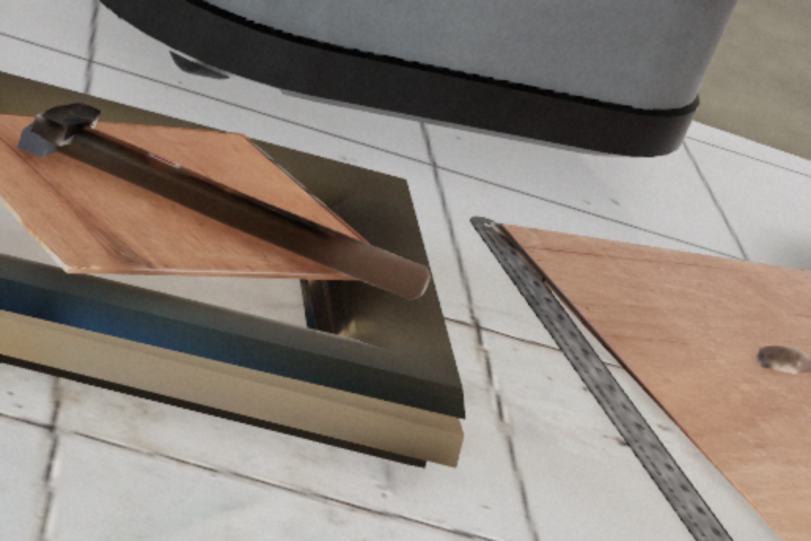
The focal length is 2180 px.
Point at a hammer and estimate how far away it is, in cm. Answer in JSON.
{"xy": [319, 241], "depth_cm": 137.9}
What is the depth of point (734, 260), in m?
1.92
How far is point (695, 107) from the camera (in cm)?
197.8
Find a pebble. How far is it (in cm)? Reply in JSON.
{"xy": [777, 356], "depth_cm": 171.9}
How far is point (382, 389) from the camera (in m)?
1.31
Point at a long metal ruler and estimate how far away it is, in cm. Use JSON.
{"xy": [668, 477], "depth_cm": 148.4}
